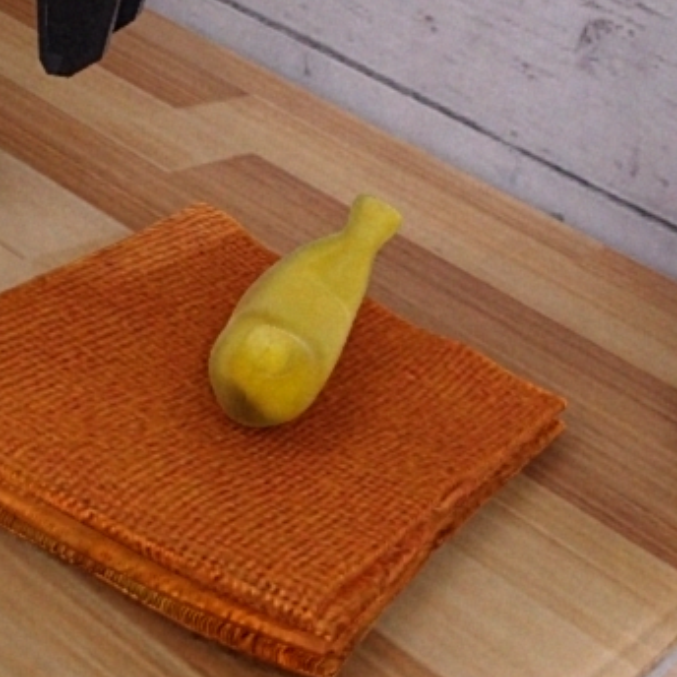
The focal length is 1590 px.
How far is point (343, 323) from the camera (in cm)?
31.3
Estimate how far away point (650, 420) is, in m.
0.35
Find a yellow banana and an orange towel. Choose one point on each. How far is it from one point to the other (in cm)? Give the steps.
Yellow banana: at (256, 386), depth ≈ 28.2 cm
Orange towel: at (313, 526), depth ≈ 27.0 cm
Offset in the image plane ≈ 2.5 cm
Depth offset = 28.2 − 27.0 = 1.2 cm
Straight-line distance = √(offset in the image plane² + depth offset²) = √(2.5² + 1.2²) = 2.8 cm
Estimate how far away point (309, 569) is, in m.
0.26
